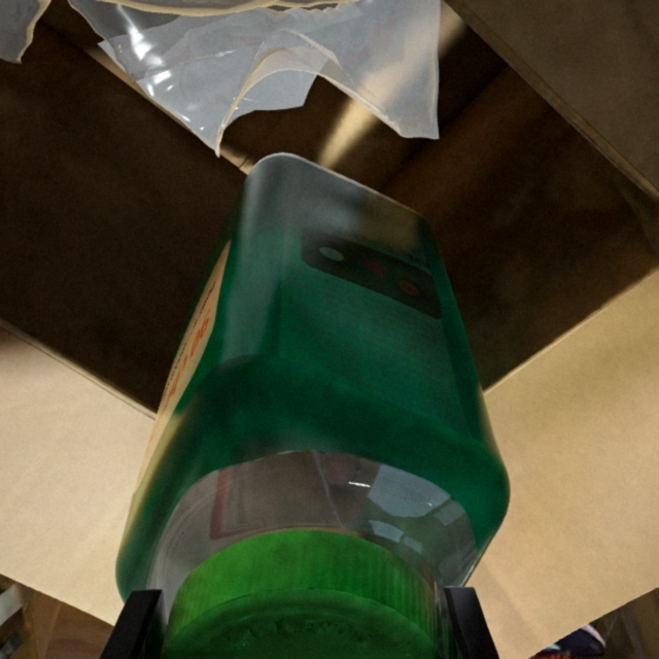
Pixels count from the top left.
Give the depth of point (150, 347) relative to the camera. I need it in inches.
12.0 inches
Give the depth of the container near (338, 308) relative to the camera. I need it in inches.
8.0 inches
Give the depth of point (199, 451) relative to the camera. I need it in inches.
6.6 inches
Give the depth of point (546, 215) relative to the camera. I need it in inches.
12.3 inches
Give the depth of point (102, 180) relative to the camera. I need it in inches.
14.4 inches
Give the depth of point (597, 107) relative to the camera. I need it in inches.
8.5 inches
